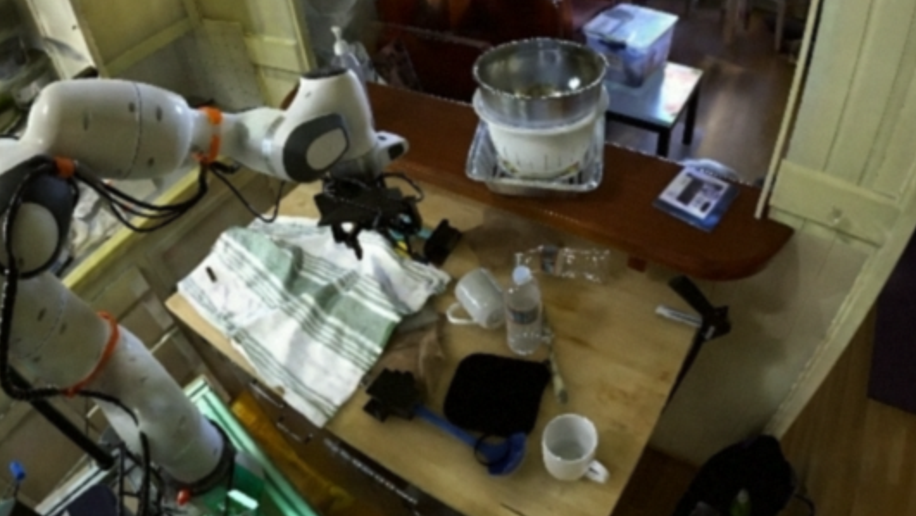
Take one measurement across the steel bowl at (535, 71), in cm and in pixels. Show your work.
Actual span ≈ 22.4 cm
Opposite edges: (477, 84), (601, 84)
Apparent span = 601 - 477 = 124 px
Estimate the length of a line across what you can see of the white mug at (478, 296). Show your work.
Actual span ≈ 10.7 cm
Opposite edges: (474, 324), (483, 269)
Apparent span = √((483 - 474)² + (324 - 269)²) = 56 px
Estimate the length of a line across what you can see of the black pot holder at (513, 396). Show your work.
Actual span ≈ 16.5 cm
Opposite edges: (450, 384), (541, 401)
Apparent span = √((541 - 450)² + (401 - 384)²) = 93 px
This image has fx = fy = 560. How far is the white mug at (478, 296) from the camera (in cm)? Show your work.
Distance = focal length · actual span / apparent span = 560 · 10.7 / 56 = 107.0 cm
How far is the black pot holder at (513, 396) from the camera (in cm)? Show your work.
Distance = focal length · actual span / apparent span = 560 · 16.5 / 93 = 99.4 cm
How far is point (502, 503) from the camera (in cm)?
81.4
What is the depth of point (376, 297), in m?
1.104
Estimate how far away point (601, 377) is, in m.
0.970
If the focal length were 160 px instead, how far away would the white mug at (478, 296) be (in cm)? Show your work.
Distance = focal length · actual span / apparent span = 160 · 10.7 / 56 = 30.6 cm
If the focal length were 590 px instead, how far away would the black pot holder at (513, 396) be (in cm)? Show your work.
Distance = focal length · actual span / apparent span = 590 · 16.5 / 93 = 104.7 cm
